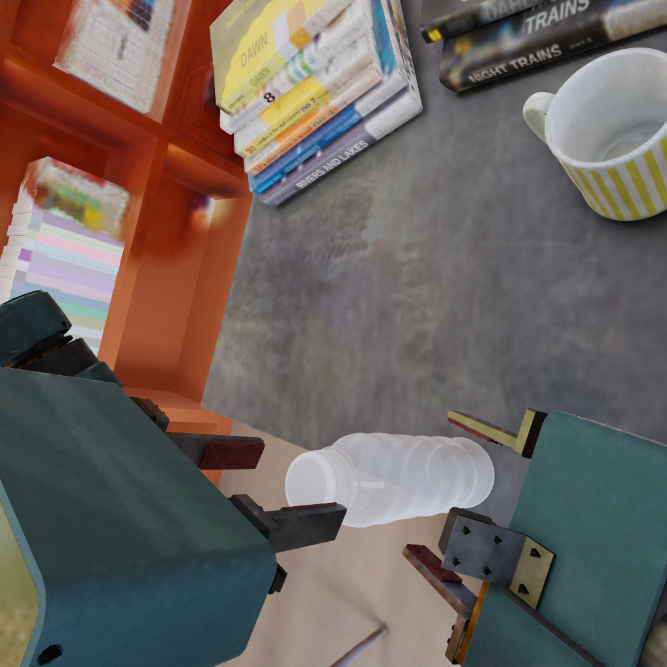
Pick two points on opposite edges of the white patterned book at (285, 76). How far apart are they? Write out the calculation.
True span ~ 22.5 cm
Endpoints: (222, 129), (371, 6)
Span in pixels = sqrt((371 - 222)**2 + (129 - 6)**2) = 193 px
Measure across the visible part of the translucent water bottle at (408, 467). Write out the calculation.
True span ~ 5.5 cm
Endpoints: (403, 434), (417, 516)
Span in pixels = sqrt((417 - 403)**2 + (516 - 434)**2) = 83 px
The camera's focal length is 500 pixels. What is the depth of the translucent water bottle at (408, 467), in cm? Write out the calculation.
Depth = focal length * true span / span in pixels = 500 * 5.5 / 83 = 33.1 cm
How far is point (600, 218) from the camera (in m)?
0.395
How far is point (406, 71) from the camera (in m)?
0.529
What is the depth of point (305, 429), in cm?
55.9
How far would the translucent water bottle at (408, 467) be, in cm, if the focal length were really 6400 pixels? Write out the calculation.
Depth = focal length * true span / span in pixels = 6400 * 5.5 / 83 = 424.1 cm
